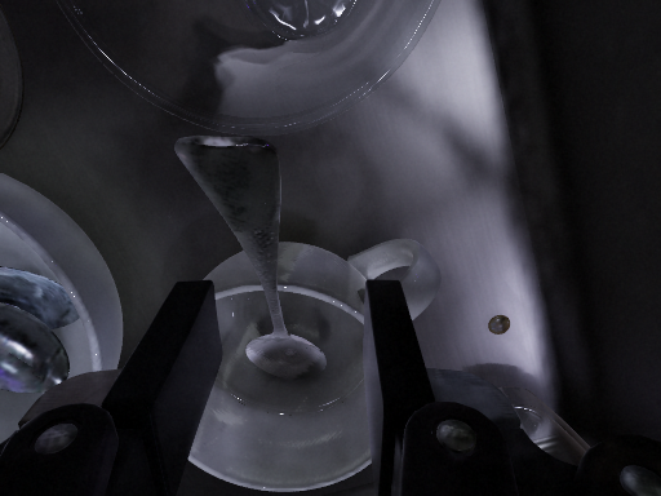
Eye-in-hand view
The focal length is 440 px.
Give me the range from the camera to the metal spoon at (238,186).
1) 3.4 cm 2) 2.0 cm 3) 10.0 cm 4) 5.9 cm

3

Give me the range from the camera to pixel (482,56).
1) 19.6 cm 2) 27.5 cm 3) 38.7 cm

1

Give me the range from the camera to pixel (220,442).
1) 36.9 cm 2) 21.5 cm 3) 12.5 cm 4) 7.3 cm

2

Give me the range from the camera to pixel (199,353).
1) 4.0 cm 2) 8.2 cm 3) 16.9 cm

2

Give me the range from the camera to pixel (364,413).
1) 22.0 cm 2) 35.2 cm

1

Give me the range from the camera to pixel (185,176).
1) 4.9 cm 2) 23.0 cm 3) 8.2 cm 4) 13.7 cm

2

